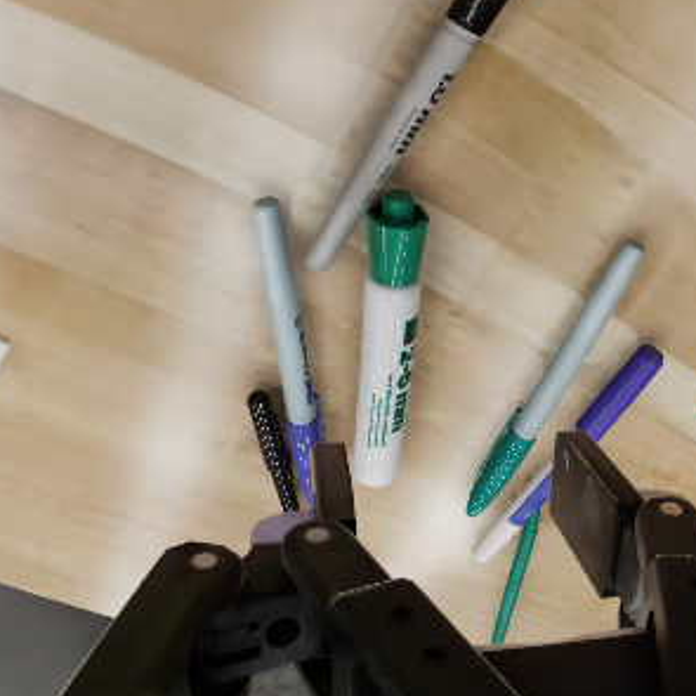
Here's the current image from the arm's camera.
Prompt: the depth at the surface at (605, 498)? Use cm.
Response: In camera coordinates, the surface at (605, 498) has a depth of 13.6 centimetres.

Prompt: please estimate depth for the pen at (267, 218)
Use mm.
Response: The pen at (267, 218) has a depth from the camera of 221 millimetres.

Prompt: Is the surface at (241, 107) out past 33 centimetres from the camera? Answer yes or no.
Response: no

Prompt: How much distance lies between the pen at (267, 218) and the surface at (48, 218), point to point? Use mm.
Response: A string stretched from the pen at (267, 218) to the surface at (48, 218) would measure 71 millimetres.

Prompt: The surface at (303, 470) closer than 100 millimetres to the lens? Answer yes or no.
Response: no

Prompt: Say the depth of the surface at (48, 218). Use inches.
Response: In this image, the depth of the surface at (48, 218) is roughly 8.8 inches.

